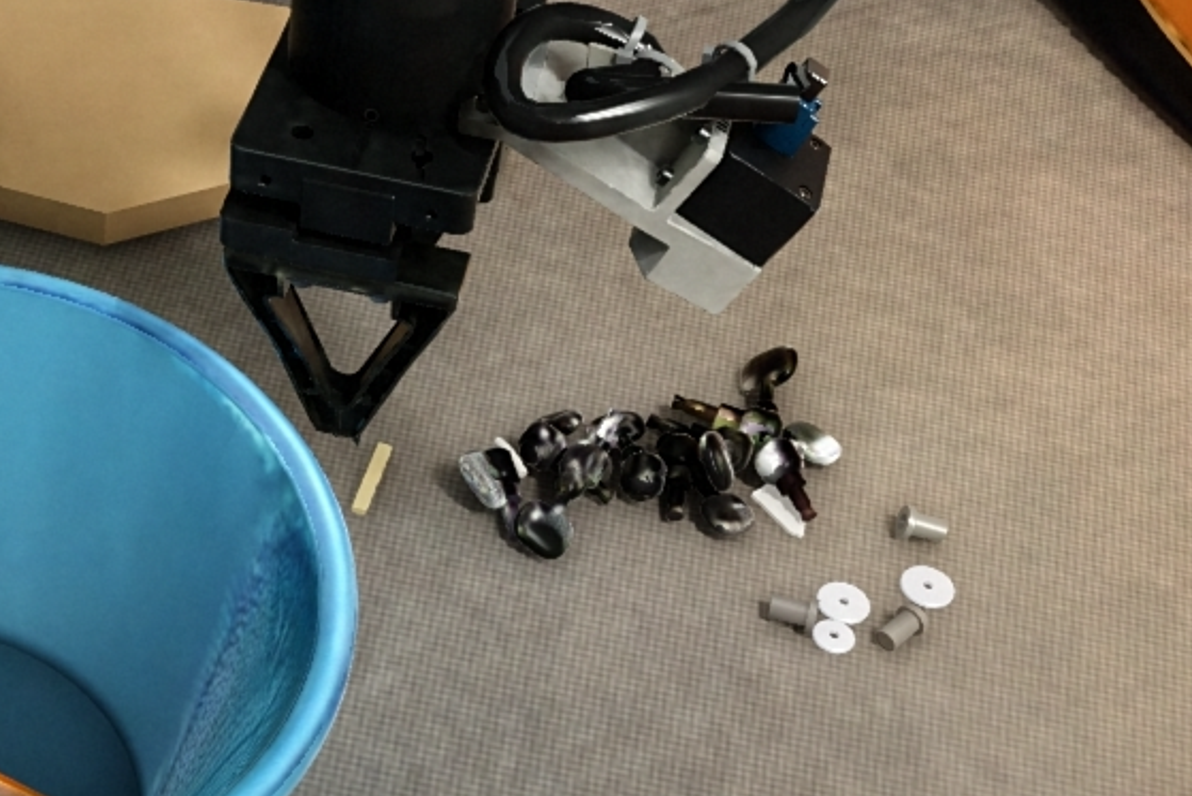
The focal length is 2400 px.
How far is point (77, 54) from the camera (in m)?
0.926
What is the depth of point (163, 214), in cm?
88.3
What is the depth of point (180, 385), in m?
0.676
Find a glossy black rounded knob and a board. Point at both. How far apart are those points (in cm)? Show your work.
Glossy black rounded knob: at (532, 523), depth ≈ 79.8 cm
Board: at (73, 62), depth ≈ 92.2 cm
Offset across the image ≈ 24.7 cm
Depth offset = 92.2 - 79.8 = 12.4 cm
Distance = √(offset across the image² + depth offset²) = √(24.7² + 12.4²) = 27.6 cm
